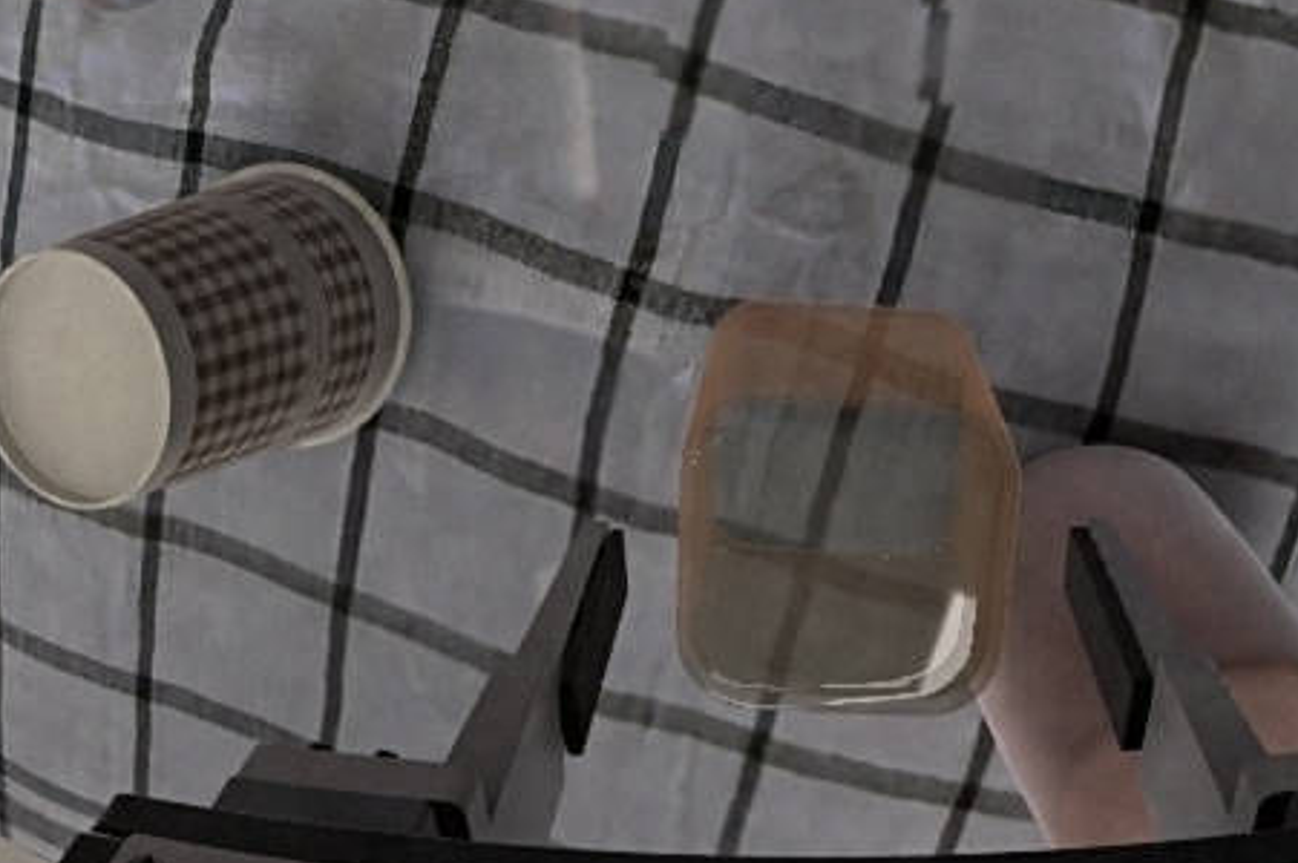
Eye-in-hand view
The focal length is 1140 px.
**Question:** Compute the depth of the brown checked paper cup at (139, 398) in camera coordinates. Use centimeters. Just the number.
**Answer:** 18.3

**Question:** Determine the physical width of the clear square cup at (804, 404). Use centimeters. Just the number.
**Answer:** 5.5

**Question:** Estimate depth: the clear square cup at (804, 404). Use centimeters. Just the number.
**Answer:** 18.3

